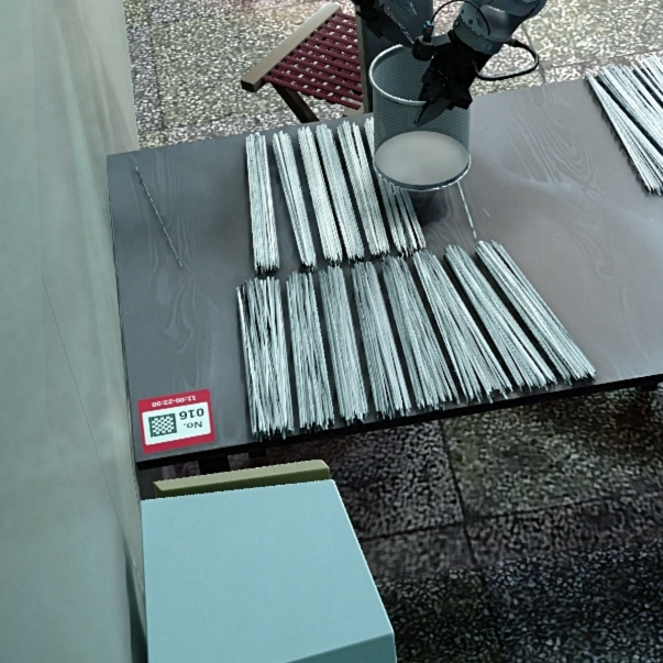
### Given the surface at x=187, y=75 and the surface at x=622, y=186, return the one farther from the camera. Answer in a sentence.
Of the surface at x=187, y=75 and the surface at x=622, y=186, the one farther from the camera is the surface at x=187, y=75.

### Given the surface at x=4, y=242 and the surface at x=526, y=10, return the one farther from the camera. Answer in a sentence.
Of the surface at x=4, y=242 and the surface at x=526, y=10, the one farther from the camera is the surface at x=526, y=10.

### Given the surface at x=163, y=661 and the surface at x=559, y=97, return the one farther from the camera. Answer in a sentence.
Of the surface at x=163, y=661 and the surface at x=559, y=97, the one farther from the camera is the surface at x=559, y=97.

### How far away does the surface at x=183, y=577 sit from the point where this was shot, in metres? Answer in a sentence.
Along the camera's viewing axis, the surface at x=183, y=577 is 2.15 meters out.

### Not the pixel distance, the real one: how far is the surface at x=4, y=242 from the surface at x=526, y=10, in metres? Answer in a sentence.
The distance from the surface at x=4, y=242 to the surface at x=526, y=10 is 1.05 meters.

